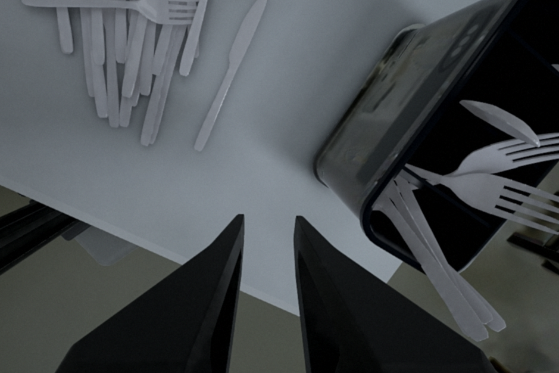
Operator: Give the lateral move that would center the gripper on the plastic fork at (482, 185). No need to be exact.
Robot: right 5 inches
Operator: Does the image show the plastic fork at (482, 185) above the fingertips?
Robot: yes
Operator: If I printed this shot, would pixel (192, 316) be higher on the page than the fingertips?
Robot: no
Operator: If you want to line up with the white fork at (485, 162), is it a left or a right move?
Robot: right
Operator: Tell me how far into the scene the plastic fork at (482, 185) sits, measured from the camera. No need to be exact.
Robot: about 6 inches
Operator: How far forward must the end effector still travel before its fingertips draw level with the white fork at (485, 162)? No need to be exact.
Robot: about 2 inches
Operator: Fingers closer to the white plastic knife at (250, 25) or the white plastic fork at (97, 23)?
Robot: the white plastic knife
